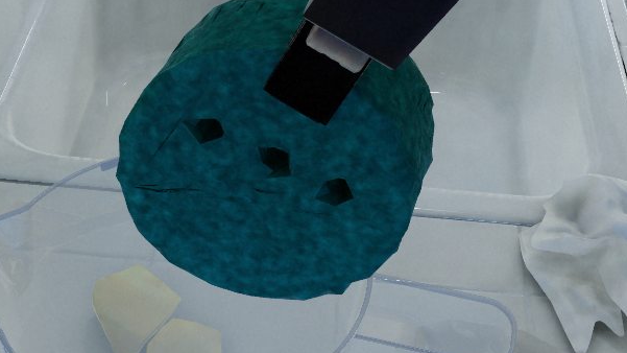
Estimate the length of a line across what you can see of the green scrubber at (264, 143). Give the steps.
Actual span ~ 8.7 cm
Opposite edges: (154, 77), (406, 229)
Span in pixels = sqrt((406 - 154)**2 + (229 - 77)**2) = 294 px
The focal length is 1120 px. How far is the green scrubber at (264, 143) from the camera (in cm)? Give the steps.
Depth = focal length * actual span / span in pixels = 1120 * 8.7 / 294 = 33.1 cm
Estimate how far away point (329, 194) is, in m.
0.336
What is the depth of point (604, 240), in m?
0.656
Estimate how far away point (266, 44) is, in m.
0.316
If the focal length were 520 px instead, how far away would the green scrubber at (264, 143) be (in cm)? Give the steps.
Depth = focal length * actual span / span in pixels = 520 * 8.7 / 294 = 15.4 cm
